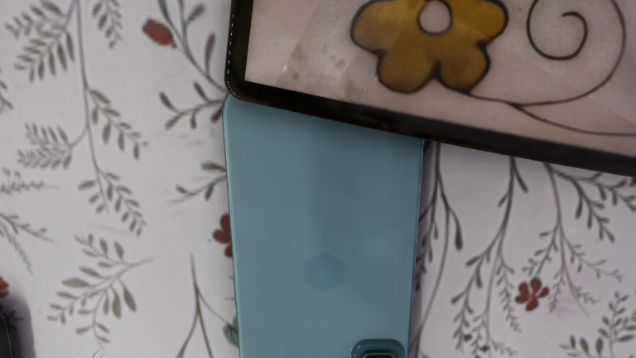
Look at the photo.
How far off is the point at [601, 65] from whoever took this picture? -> roughly 13.6 cm
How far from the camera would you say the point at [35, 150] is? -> roughly 15.7 cm
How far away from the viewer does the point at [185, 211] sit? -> roughly 16.5 cm
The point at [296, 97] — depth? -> roughly 13.3 cm
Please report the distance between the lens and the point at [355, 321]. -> roughly 17.0 cm
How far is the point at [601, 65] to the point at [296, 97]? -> roughly 10.1 cm
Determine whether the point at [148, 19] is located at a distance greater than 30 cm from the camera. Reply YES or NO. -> NO
